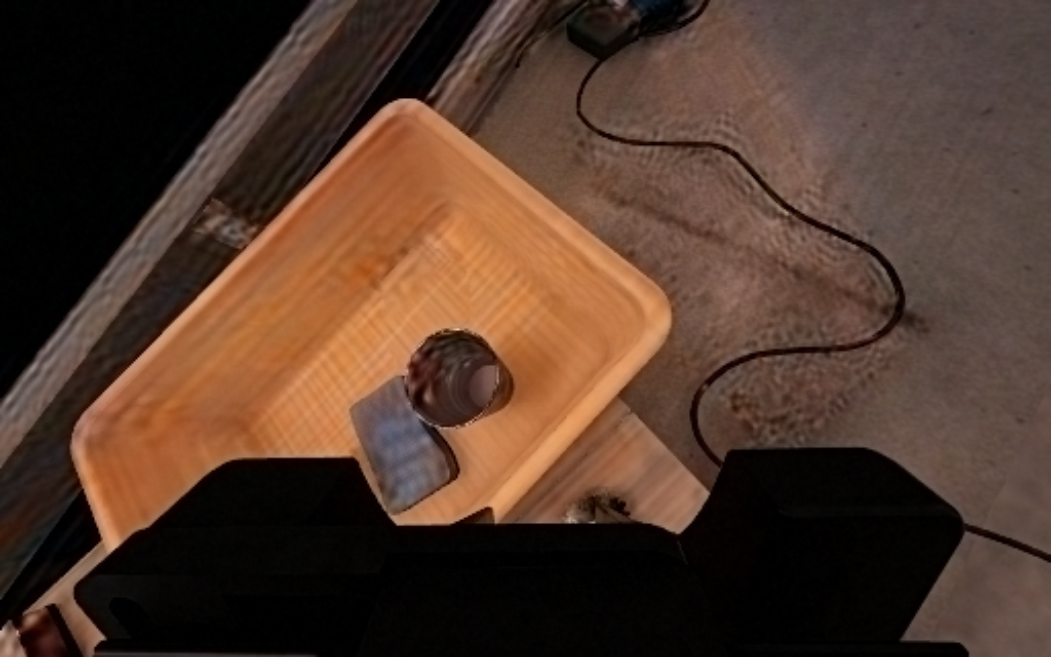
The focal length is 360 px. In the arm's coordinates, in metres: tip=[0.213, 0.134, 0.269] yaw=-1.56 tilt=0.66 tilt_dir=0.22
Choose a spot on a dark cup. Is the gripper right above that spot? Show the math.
Dark cup: at (475, 376)
Where the gripper would land: (577, 460)
Gap right in the image ≈ -0.098 m
Gap up in the image ≈ 0.081 m
Image right, in the arm's axes = (cos(yaw), sin(yaw)) = (cos(-1.56), sin(-1.56)) = (0.011, -1.000)
Image up, in the arm's axes = (-sin(yaw), cos(yaw)) = (1.000, 0.011)
Move = gap right · image right + gap up · image up = -0.098 · (0.011, -1.000) + 0.081 · (1.000, 0.011) = (0.080, 0.099) m
Target = tip + move = (0.213, 0.134) + (0.080, 0.099) = (0.293, 0.233) m
Length of the move = √(0.080² + 0.099²) = 0.127 m
Lined up (within 0.02 m)? 0.127 ≥ 0.02, so no
